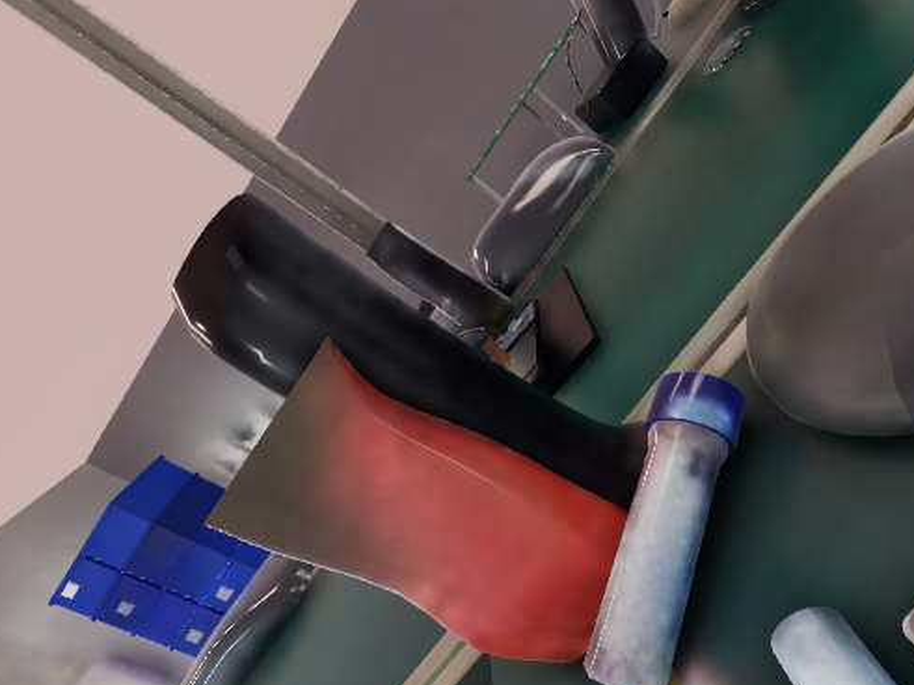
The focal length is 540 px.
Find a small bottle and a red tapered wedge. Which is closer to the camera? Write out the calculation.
Small bottle: pixel (639, 572), depth ≈ 17.5 cm
Red tapered wedge: pixel (527, 559), depth ≈ 20.3 cm
Depths: 17.5 < 20.3
Closer to the camera: small bottle
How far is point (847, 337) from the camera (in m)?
0.160
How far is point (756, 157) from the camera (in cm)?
33.5
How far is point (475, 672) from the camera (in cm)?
27.1
